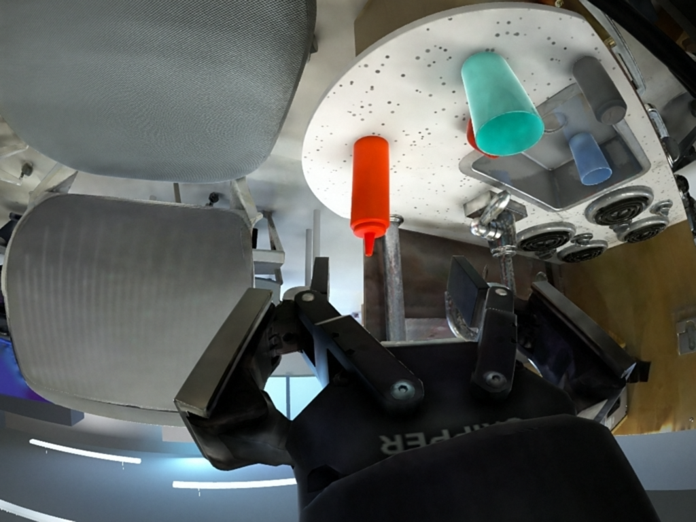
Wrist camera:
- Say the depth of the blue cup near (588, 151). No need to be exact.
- Roughly 32 cm.
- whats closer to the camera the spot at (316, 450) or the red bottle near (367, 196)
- That would be the spot at (316, 450).
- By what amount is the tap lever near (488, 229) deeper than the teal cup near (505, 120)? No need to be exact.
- by 18 cm
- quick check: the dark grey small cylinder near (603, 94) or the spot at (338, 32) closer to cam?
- The nearer one is the dark grey small cylinder near (603, 94).
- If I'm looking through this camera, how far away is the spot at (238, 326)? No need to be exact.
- I'd say 9 cm.
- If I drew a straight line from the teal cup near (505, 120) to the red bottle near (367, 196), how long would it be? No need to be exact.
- Estimated: 13 cm.
